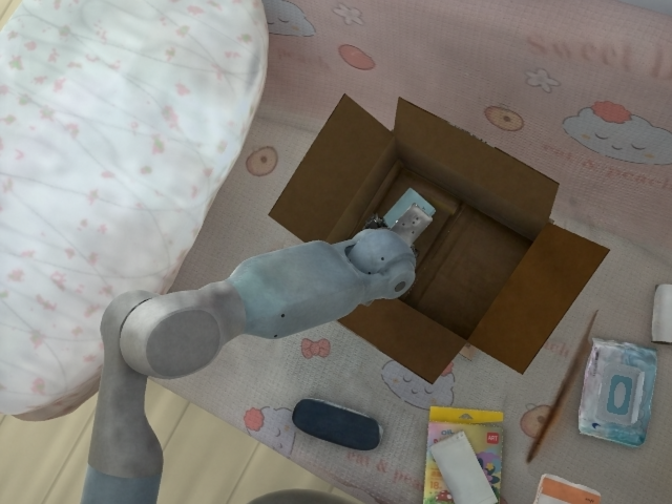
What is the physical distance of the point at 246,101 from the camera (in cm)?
140.1

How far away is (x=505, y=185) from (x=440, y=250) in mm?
246

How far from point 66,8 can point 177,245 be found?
39.8 centimetres

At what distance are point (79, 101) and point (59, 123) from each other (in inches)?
1.75

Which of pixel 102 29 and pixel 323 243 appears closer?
pixel 323 243

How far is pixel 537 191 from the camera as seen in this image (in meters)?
1.360

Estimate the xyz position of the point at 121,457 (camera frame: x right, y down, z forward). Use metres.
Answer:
(-0.244, 0.233, 1.018)

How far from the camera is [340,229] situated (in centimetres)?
152.5

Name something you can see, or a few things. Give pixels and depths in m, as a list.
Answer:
- crayon box [490, 452]: 1.530 m
- white rectangular slab [459, 482]: 1.522 m
- navy oval case [370, 431]: 1.553 m
- baby wipes pack [625, 389]: 1.498 m

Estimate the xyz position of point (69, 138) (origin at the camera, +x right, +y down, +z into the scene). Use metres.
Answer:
(-0.398, -0.170, 1.340)

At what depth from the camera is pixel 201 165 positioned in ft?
4.480

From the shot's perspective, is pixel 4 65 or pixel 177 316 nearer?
pixel 177 316

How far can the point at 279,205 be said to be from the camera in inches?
55.03

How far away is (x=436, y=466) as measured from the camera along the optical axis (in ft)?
5.045

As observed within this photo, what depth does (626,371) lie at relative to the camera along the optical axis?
1503 millimetres

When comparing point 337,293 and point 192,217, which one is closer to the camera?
point 337,293

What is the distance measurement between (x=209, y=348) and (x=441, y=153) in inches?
22.85

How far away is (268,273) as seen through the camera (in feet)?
3.689
